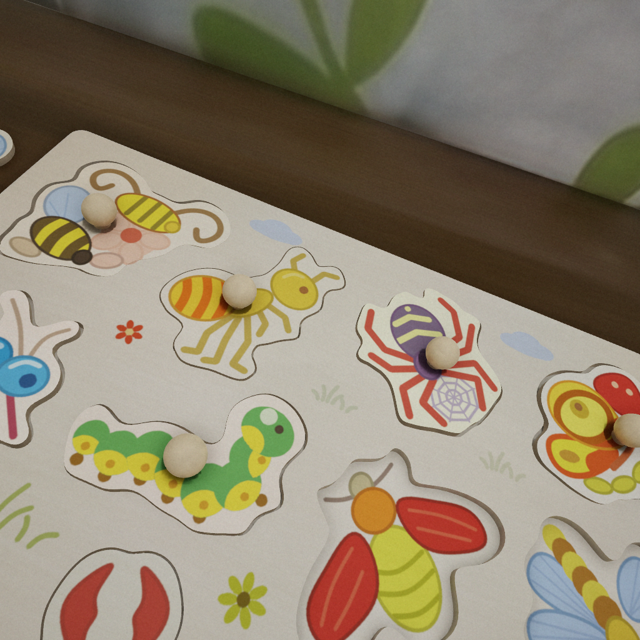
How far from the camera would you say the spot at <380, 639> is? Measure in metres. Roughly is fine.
0.13 m

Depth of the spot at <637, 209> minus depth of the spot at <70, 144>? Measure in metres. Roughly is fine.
0.08 m

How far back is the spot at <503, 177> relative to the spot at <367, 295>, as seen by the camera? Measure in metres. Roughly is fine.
0.08 m

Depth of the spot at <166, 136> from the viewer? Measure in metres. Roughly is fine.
0.24 m

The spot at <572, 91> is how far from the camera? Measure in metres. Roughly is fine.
0.25 m

